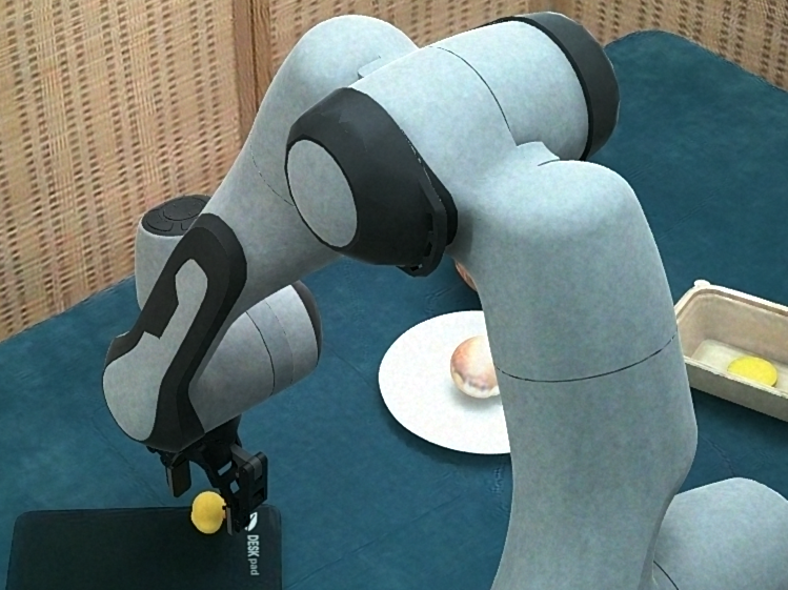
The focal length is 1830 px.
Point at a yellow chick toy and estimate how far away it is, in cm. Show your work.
Location: (215, 513)
Endpoints: (208, 491), (208, 532)
Size in the image = 532 - 491 = 41 px
Physical size ~ 3.8 cm
Depth = focal length * physical size / size in the image = 1830 * 3.8 / 41 = 169.6 cm
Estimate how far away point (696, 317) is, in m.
1.852
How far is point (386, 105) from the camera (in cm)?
104.9
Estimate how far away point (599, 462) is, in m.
1.051
